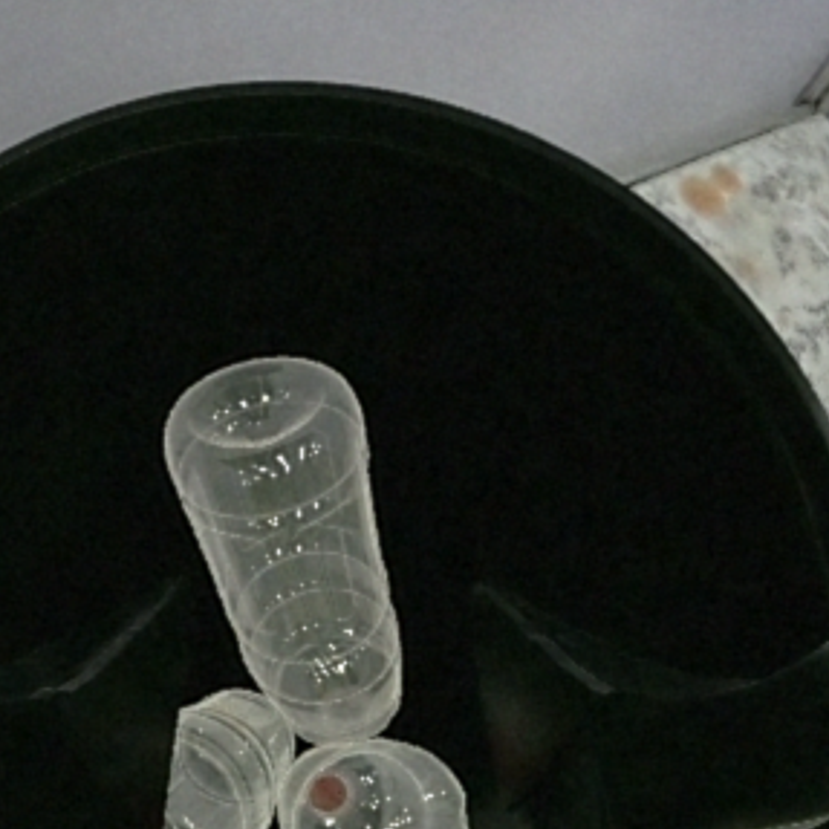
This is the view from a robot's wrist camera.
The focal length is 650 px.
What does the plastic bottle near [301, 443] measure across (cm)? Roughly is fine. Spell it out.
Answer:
five centimetres
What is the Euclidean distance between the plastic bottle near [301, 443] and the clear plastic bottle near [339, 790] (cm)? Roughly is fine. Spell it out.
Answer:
eleven centimetres
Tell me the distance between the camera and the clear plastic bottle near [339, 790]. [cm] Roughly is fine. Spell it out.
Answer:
twenty centimetres
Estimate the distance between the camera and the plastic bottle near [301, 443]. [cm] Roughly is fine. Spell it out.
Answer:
seventeen centimetres
